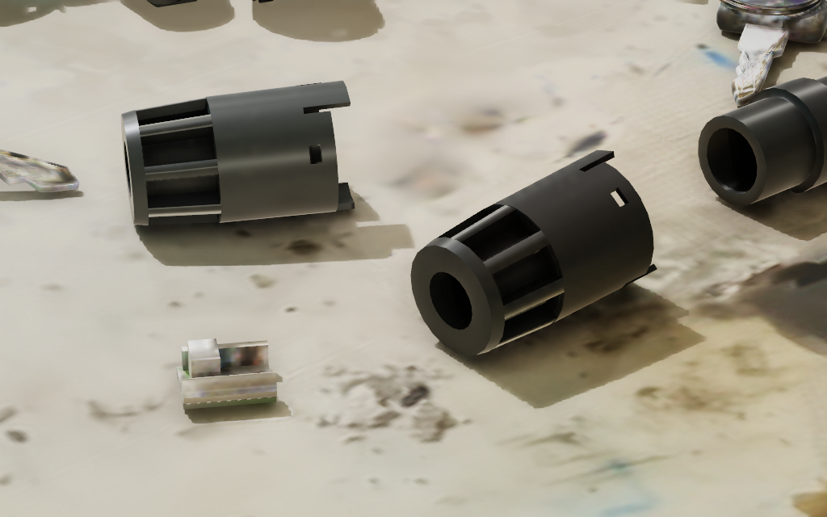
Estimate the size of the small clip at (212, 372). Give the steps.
Physical span ~ 1.6 cm
Edges: (177, 375), (269, 368)
Span in pixels = sqrt((269 - 177)**2 + (375 - 368)**2) = 92 px
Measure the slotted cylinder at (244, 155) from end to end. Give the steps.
Physical span ~ 3.9 cm
Edges: (125, 168), (335, 146)
Span in pixels = sqrt((335 - 125)**2 + (168 - 146)**2) = 211 px
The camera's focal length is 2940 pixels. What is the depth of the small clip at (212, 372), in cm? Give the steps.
Distance = focal length * physical span / span in pixels = 2940 * 1.6 / 92 = 51.1 cm
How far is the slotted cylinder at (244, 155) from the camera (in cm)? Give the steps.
Distance = focal length * physical span / span in pixels = 2940 * 3.9 / 211 = 54.3 cm
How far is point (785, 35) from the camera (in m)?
0.623
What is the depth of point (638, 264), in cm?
52.8
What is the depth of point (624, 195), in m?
0.524
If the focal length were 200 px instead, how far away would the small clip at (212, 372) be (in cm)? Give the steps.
Distance = focal length * physical span / span in pixels = 200 * 1.6 / 92 = 3.5 cm
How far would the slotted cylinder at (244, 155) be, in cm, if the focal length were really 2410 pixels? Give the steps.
Distance = focal length * physical span / span in pixels = 2410 * 3.9 / 211 = 44.5 cm
